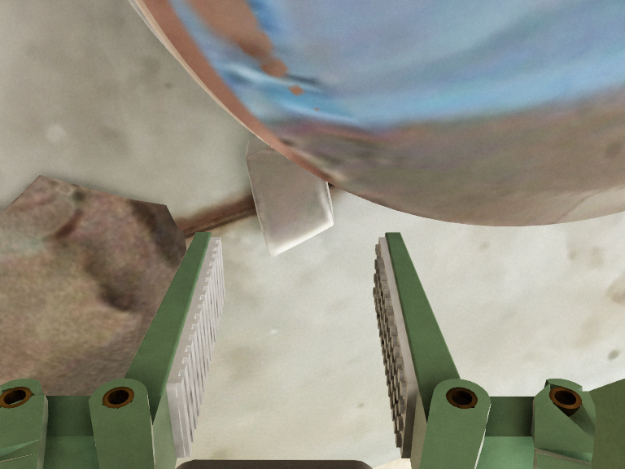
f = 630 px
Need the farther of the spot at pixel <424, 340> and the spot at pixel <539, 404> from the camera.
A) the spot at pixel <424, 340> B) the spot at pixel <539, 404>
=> A)
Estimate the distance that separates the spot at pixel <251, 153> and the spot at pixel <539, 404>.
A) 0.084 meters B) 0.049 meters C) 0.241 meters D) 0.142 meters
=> D)
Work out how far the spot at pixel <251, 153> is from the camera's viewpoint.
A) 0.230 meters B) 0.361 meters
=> A)
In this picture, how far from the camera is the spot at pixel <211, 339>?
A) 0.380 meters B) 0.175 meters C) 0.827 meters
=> B)
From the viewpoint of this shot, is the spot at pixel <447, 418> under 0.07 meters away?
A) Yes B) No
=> B)
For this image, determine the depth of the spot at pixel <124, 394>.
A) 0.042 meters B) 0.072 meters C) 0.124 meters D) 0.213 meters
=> C)
